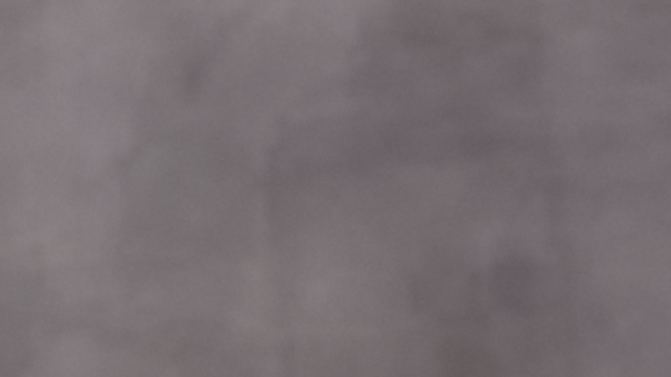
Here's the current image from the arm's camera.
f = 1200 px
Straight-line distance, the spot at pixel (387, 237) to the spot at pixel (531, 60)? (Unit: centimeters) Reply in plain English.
Roughly 0.4 cm in a straight line.
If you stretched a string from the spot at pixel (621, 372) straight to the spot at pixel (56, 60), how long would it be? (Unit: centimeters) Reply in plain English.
Roughly 1.1 cm in a straight line.
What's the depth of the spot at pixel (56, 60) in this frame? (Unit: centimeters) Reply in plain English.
The depth is 2.0 cm.
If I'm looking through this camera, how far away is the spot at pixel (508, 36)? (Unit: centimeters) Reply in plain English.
That's 2.1 cm.
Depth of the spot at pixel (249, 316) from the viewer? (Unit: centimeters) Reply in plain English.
Somewhere near 1.9 cm.
